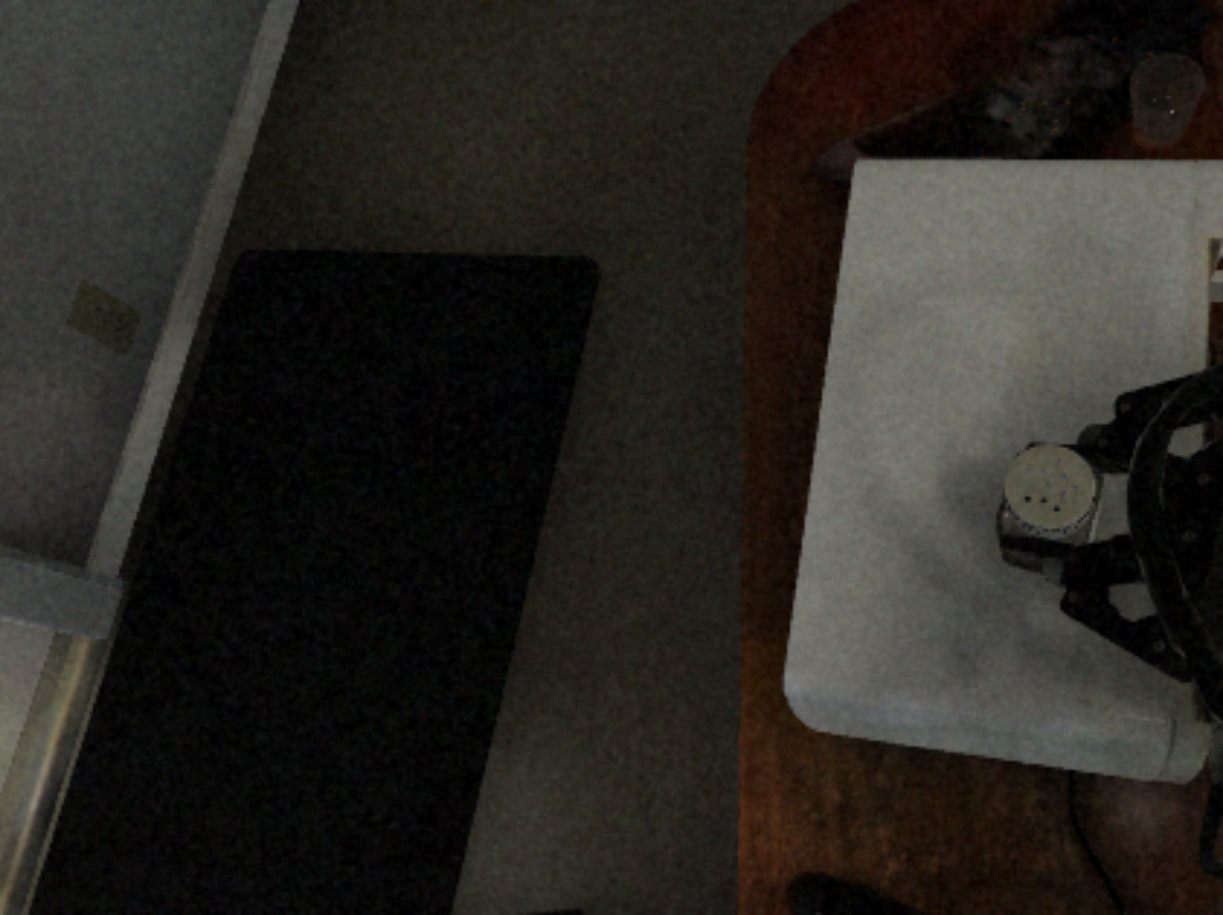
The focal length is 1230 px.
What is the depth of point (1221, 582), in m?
0.413
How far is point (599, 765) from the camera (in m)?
1.724
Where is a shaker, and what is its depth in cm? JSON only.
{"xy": [1009, 527], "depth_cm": 58.7}
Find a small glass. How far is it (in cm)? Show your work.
Pixel: (1177, 91)
Edge pixels: (1167, 53), (1167, 145)
Size in pixels = 145 − 53 = 92 px
Actual size ≈ 6.9 cm
Distance = focal length × actual size ÷ size in pixels = 1230 × 6.9 ÷ 92 = 92.2 cm
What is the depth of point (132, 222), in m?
2.034
